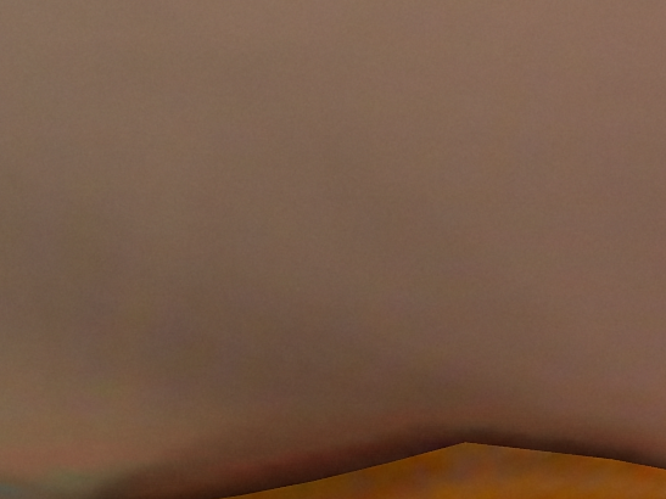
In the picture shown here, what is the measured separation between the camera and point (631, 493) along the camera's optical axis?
10.2 cm

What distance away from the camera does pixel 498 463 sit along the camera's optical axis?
0.101m

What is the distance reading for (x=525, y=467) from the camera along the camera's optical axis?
0.333ft

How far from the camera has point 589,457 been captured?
102 mm

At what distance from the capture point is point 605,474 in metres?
0.102

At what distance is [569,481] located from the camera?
0.102 meters

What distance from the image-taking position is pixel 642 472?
10.2cm

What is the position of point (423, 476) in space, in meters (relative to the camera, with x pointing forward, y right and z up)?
(0.102, 0.007, -0.017)

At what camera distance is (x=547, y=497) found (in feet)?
0.336

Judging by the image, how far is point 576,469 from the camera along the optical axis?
10.2 cm
